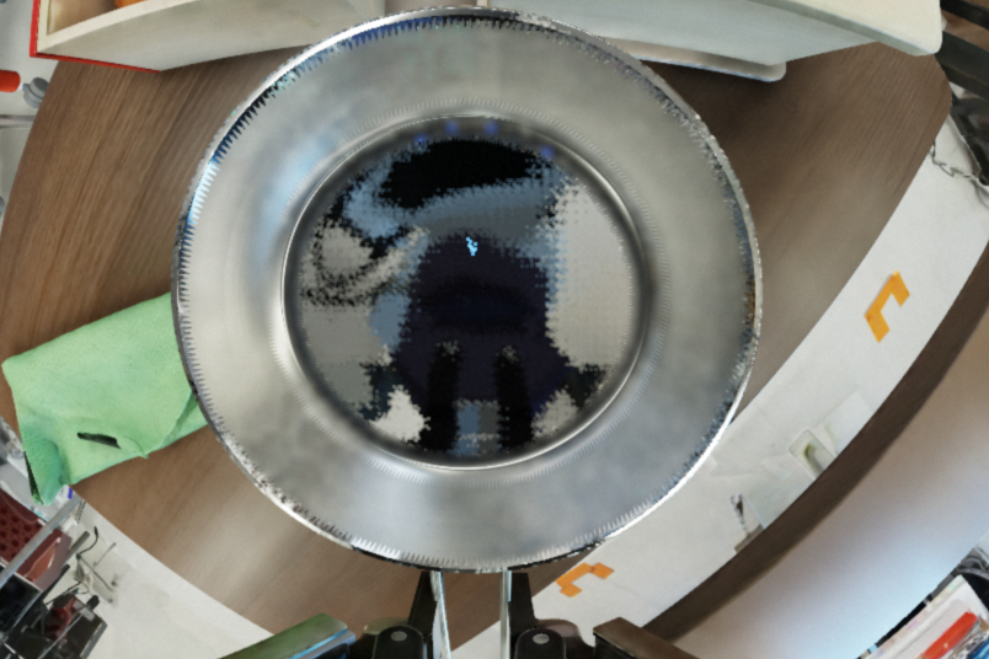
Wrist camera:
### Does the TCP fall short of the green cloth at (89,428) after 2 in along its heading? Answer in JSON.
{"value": true}

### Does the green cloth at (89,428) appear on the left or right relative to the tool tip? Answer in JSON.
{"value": "left"}

